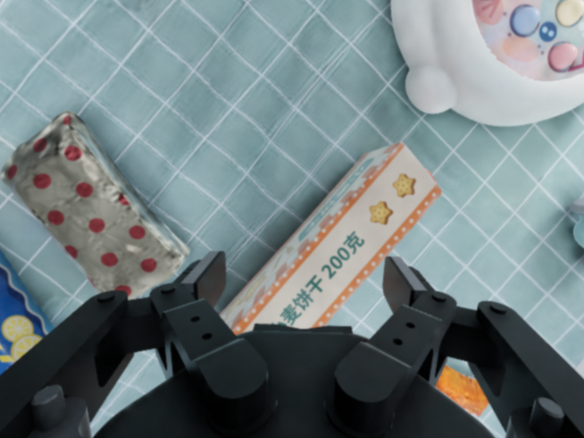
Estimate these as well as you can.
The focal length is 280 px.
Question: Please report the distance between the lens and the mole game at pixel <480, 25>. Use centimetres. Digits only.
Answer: 20.1

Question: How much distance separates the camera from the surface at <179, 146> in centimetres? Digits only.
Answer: 25.6

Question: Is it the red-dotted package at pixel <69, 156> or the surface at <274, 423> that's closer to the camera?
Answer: surface at <274, 423>

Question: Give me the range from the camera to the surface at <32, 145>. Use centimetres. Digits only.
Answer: 22.4

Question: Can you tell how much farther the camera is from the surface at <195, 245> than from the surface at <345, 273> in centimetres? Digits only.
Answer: 8.0

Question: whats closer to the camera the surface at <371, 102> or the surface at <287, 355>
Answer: surface at <287, 355>

